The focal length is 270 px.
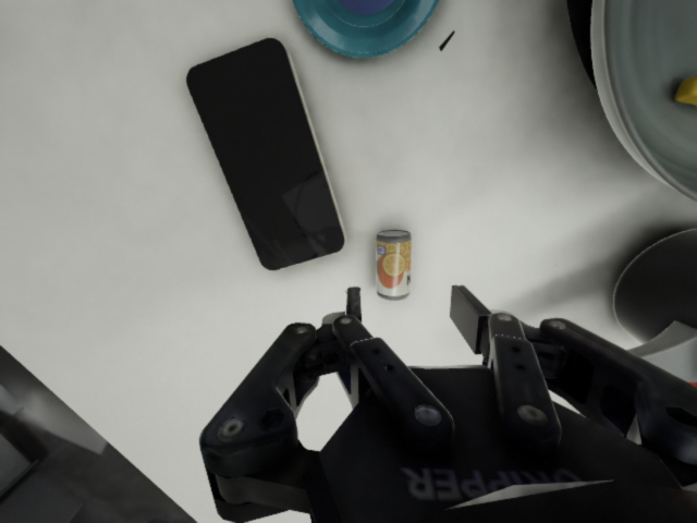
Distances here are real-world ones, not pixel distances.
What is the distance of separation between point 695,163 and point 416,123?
0.571ft

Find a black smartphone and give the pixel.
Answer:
(251, 151)

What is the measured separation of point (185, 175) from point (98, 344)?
19.0 cm

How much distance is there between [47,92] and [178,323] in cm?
19.8

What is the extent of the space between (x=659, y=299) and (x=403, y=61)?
24.4 cm

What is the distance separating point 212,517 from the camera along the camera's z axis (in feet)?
1.089

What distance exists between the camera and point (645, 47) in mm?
155

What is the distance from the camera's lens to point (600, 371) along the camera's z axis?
0.093 m

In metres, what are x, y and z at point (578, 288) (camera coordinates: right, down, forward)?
(0.199, 0.023, 0.237)

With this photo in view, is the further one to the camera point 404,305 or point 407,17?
point 404,305

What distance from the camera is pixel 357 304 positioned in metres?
0.138

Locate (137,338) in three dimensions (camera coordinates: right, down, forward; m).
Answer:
(-0.199, 0.073, 0.259)

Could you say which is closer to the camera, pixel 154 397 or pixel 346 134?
pixel 346 134

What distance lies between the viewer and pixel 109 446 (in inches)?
51.07

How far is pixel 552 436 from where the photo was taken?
0.202 ft

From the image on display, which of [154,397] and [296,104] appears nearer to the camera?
[296,104]

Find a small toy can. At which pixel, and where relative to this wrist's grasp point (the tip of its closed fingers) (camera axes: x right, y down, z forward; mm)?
[399,260], offset (4, -24, 36)

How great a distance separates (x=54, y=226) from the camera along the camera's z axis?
0.750 feet

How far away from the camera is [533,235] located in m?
0.225
